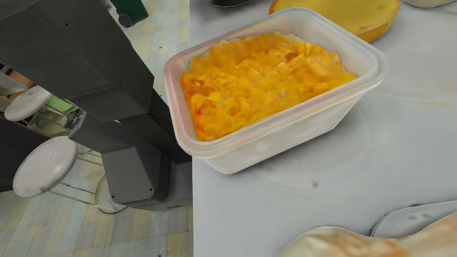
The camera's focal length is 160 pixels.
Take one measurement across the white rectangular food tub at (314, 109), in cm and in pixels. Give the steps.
Physical span ≈ 20.8 cm
Edge pixels: (173, 127), (365, 42)
Apparent span = √((365 − 173)² + (127 − 42)²) = 210 px
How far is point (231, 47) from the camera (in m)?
0.221
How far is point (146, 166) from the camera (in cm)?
73.3
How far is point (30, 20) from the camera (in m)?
0.263
